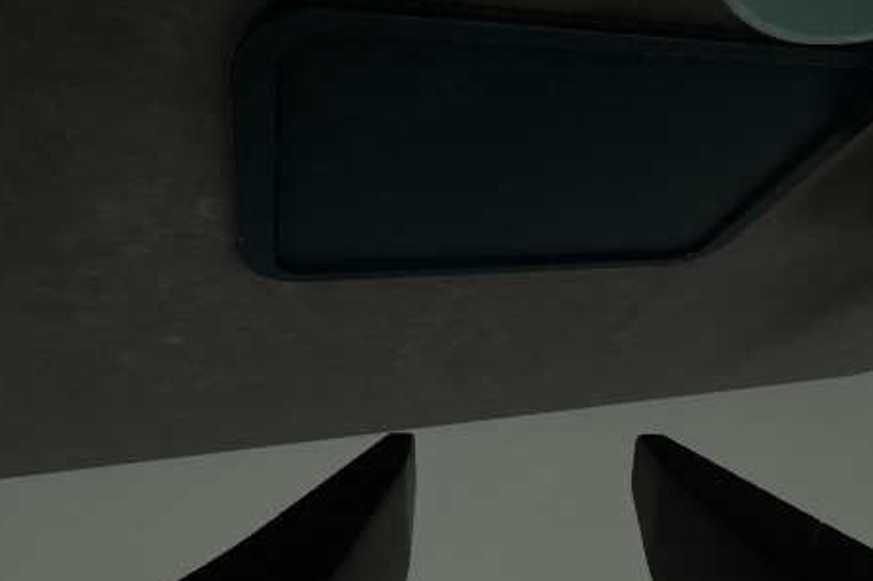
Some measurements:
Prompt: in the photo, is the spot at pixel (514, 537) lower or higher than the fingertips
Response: Lower

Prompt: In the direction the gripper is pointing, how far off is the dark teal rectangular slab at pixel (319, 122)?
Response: About 6.1 inches

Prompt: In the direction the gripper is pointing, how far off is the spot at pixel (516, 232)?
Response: About 9.6 inches

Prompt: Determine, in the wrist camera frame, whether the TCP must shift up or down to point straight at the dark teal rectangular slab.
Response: Up

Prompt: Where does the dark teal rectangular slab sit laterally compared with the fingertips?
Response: Left by 2.5 inches

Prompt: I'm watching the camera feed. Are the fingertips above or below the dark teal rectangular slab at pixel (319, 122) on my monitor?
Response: Below

